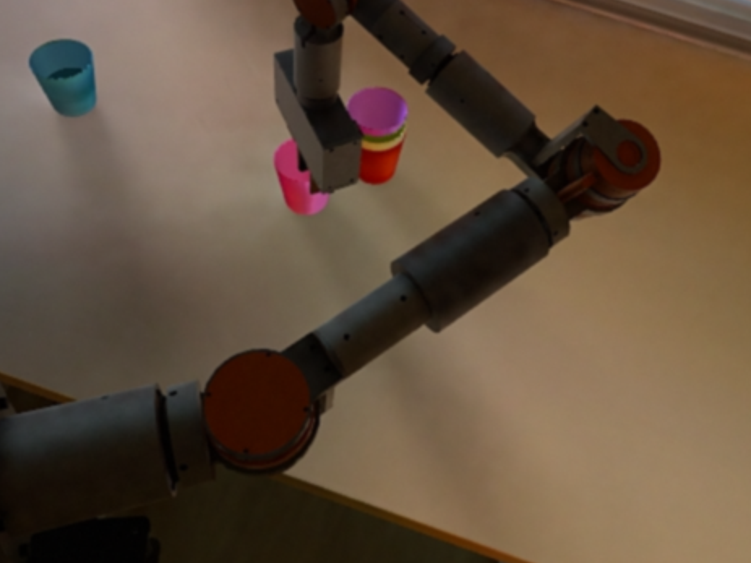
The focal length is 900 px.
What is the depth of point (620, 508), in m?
0.97
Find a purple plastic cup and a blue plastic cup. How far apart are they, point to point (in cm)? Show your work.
Purple plastic cup: at (391, 109), depth ≈ 117.2 cm
Blue plastic cup: at (65, 73), depth ≈ 120.3 cm
Offset in the image plane ≈ 44.5 cm
Depth offset = 120.3 - 117.2 = 3.1 cm
Straight-line distance = √(offset in the image plane² + depth offset²) = √(44.5² + 3.1²) = 44.6 cm
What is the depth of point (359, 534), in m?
1.63
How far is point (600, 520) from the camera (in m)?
0.96
